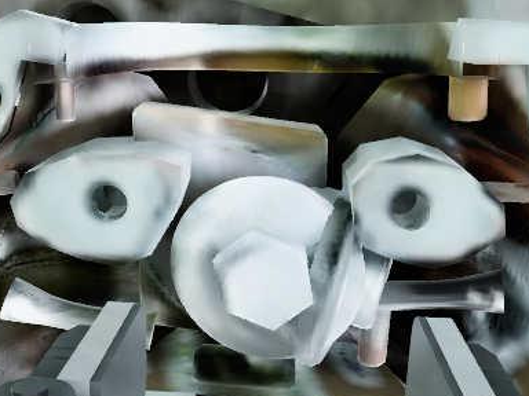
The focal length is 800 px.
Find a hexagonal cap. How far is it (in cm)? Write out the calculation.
Location: (256, 222)
Edge pixels: (225, 346), (263, 176)
Size in pixels = sqrt((263 - 225)**2 + (346 - 176)**2) = 174 px
Actual size ~ 3.8 cm
Distance = focal length * actual size / size in pixels = 800 * 3.8 / 174 = 17.5 cm
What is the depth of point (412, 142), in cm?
17.4
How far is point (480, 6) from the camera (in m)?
0.21
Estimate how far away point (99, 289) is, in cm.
20.3
